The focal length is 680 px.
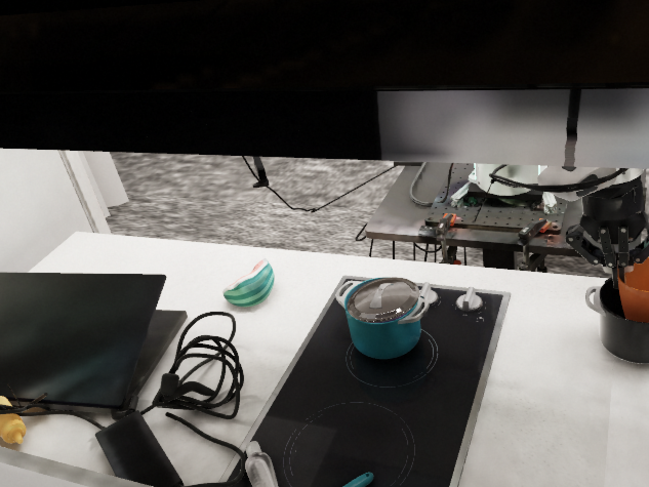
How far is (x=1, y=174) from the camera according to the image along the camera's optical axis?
1.45 m

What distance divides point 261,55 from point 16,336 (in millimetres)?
895

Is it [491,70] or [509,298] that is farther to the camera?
[509,298]

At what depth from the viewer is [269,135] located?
43.0 cm

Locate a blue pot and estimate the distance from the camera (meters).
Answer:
(392, 335), 1.000 meters

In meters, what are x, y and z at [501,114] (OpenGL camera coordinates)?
(0.095, 0.069, -0.364)

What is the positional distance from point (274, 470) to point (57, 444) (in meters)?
0.35

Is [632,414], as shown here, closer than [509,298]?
Yes

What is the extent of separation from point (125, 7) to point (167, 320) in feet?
2.27

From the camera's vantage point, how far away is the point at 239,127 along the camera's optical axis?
43.5 centimetres

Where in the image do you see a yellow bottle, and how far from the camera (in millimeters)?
[6,423], 1017 millimeters

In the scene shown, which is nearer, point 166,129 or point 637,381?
point 166,129

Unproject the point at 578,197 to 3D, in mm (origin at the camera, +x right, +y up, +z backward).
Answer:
(310, 56, -825)

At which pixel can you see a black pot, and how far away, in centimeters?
(643, 336), 91.8 centimeters

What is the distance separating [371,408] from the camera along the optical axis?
37.85 inches

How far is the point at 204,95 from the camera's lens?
43.2 centimetres

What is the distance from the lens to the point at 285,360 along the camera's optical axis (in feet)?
3.56

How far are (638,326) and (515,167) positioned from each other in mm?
675

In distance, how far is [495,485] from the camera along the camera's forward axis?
83.0 cm

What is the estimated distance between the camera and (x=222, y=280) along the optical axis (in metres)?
1.30
